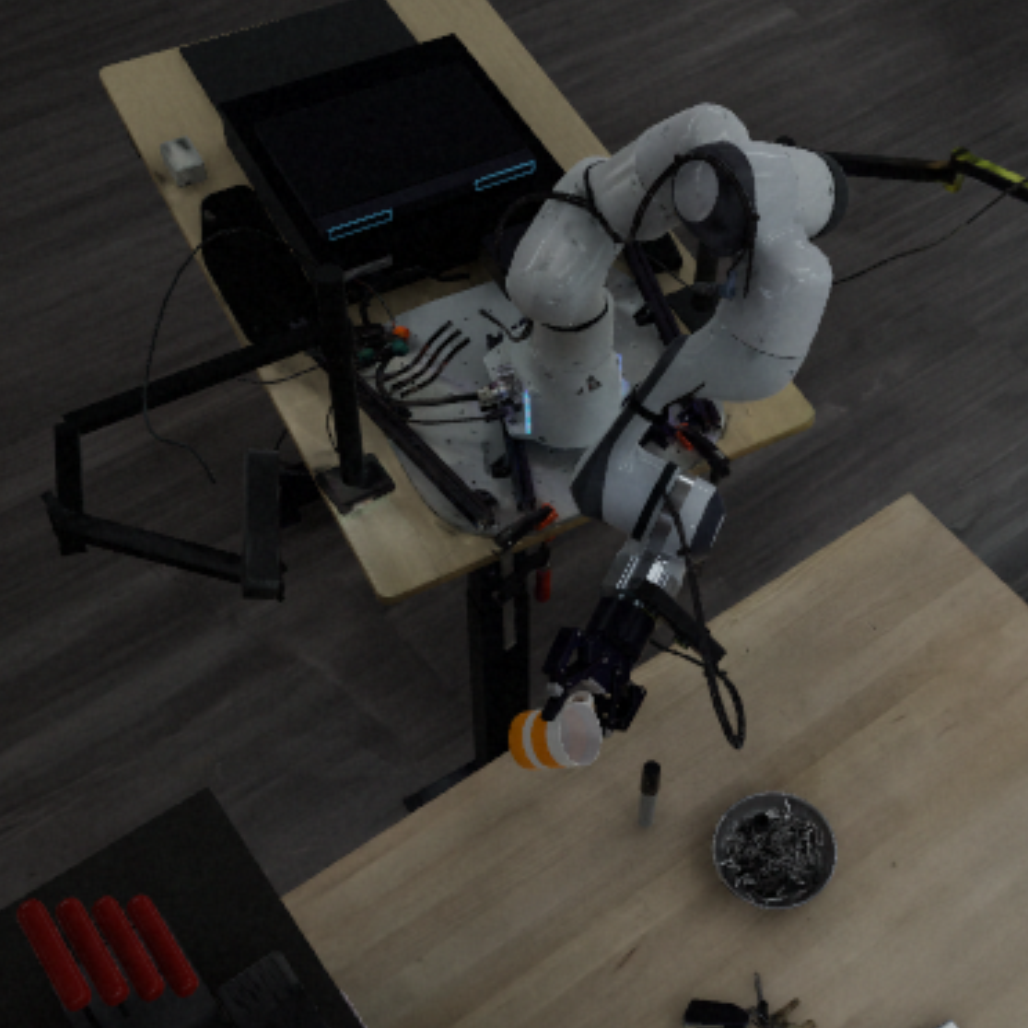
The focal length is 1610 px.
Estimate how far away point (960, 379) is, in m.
3.57
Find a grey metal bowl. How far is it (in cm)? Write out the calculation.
Pixel: (761, 800)
Endpoints: (710, 849), (837, 849)
Apparent size = 837 - 710 = 127 px
True size: about 14.8 cm
Distance = focal length * true size / apparent size = 1610 * 14.8 / 127 = 187.6 cm
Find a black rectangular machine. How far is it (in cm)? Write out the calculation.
Pixel: (379, 145)
Endpoints: (287, 183), (500, 112)
Apparent size = sqrt((500 - 287)^2 + (183 - 112)^2) = 225 px
True size: about 35.8 cm
Distance = focal length * true size / apparent size = 1610 * 35.8 / 225 = 256.2 cm
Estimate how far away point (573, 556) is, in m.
3.20
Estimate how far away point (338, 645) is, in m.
3.04
